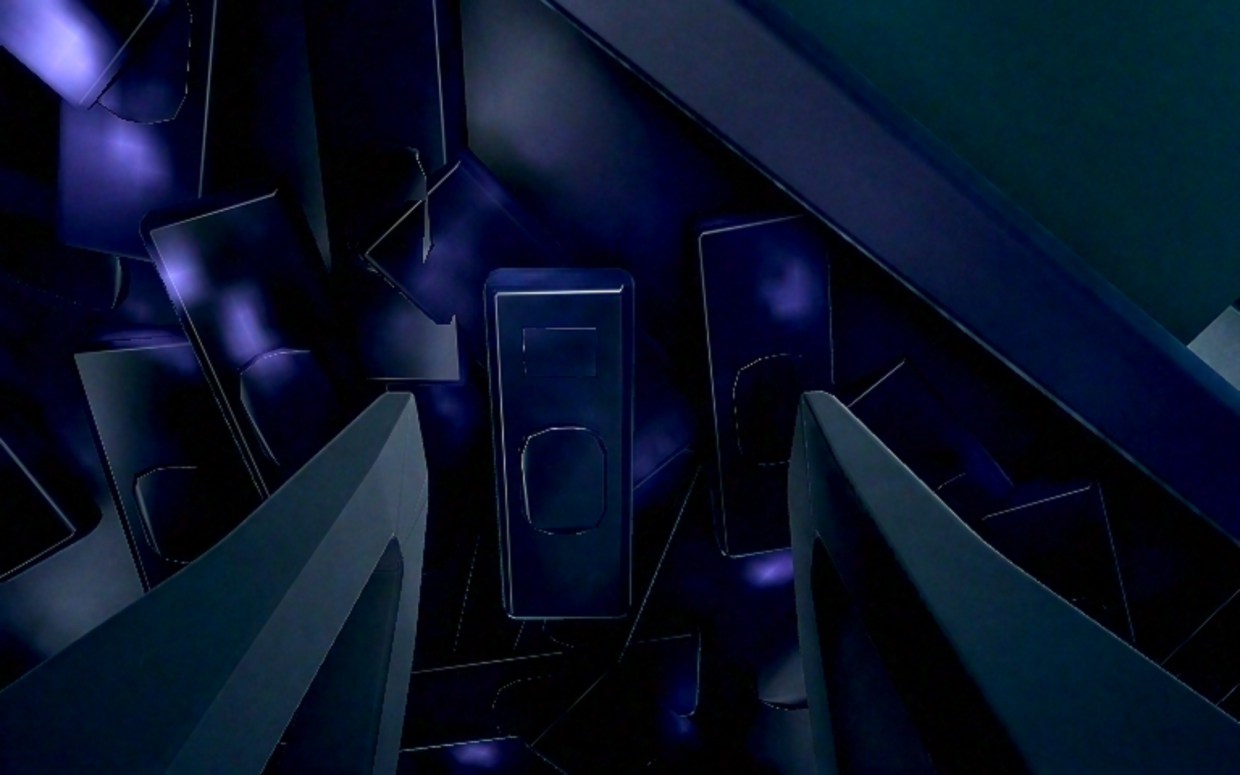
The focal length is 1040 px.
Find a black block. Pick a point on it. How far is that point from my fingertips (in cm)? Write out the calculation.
Where the fingertips would meet: at (607, 435), depth ~ 11.0 cm
Black block: at (540, 433), depth ~ 11.6 cm
Forward = object depth - fingertip depth = 11.6 - 11.0 = 0.6 cm
Right of the fingertips ~ -0.8 cm
Down from the fingertips ~ 0.0 cm
Total distance = sqrt(forward**2 + right**2 + down**2) = sqrt(0.6**2 + (-0.8)**2 + 0.0**2) = 1.0 cm
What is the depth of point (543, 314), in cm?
10.9
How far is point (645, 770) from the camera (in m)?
0.147
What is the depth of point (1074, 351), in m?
0.117
